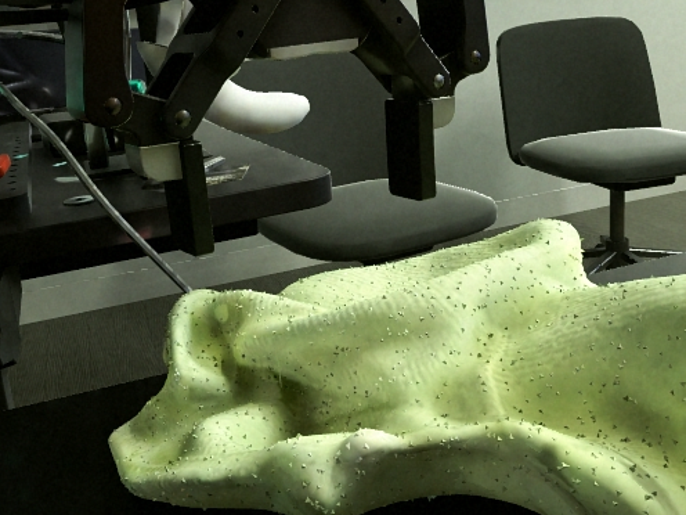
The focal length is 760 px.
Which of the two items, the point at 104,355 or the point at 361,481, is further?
the point at 104,355

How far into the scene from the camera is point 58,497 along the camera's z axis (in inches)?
9.54

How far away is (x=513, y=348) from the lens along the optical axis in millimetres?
218

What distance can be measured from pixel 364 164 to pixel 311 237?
50.6cm

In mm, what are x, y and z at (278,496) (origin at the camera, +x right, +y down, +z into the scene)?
(-17, 63, 204)

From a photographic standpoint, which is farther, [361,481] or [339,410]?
[339,410]

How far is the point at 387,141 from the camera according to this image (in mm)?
295

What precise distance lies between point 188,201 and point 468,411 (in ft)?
0.339

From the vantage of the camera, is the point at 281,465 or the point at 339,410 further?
the point at 339,410

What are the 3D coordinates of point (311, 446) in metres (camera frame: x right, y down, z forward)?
(-0.008, 0.048, 0.195)

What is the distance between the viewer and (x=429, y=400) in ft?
0.689

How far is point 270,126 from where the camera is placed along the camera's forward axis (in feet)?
1.755

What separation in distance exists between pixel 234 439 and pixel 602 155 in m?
1.906

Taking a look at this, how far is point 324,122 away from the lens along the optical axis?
1.930 m

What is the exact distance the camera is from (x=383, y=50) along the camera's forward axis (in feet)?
0.867

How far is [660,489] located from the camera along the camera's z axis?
0.562ft

